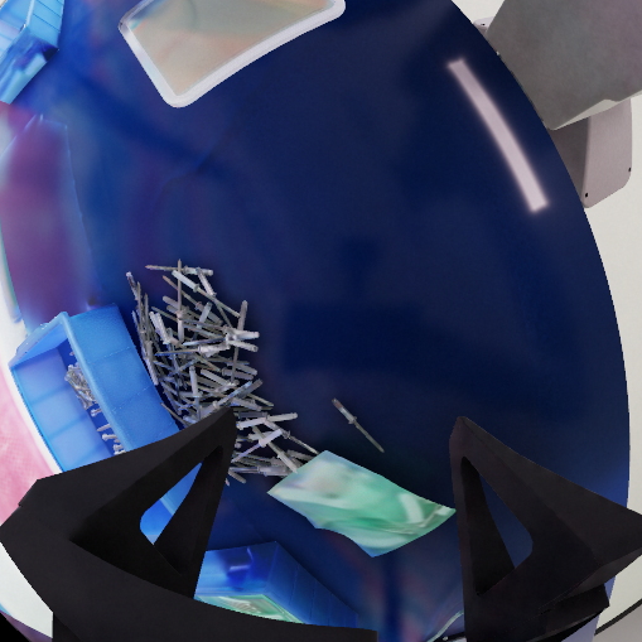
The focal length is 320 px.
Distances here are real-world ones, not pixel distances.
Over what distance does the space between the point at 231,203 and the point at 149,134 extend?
7.9cm

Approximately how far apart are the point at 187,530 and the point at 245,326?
4.36 inches

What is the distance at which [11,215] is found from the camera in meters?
0.18

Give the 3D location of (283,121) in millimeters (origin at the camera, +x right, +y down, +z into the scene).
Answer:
(-22, -106, 148)

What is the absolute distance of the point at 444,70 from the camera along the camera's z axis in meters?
0.13

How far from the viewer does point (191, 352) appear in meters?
0.17

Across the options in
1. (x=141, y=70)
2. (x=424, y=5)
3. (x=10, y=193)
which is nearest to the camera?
(x=424, y=5)

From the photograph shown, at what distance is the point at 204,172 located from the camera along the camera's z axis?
0.516ft

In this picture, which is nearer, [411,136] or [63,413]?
[411,136]

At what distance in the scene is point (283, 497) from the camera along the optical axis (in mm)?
184

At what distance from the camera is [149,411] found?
17.1 centimetres

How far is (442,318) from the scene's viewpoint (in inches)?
6.29

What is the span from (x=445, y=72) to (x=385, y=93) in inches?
1.60

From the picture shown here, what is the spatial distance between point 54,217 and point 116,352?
12.5 centimetres

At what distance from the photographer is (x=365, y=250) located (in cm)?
15.7

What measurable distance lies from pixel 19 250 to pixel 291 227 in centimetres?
24.8

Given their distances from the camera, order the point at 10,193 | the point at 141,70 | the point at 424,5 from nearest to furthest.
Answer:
the point at 424,5 → the point at 141,70 → the point at 10,193

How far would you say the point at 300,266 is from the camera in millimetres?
162

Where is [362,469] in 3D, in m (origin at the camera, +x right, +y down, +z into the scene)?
(0.022, 0.083, 0.164)

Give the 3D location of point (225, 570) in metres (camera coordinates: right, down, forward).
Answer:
(-0.076, 0.193, 0.187)

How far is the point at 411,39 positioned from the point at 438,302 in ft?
0.51

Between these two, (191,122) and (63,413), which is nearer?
(191,122)
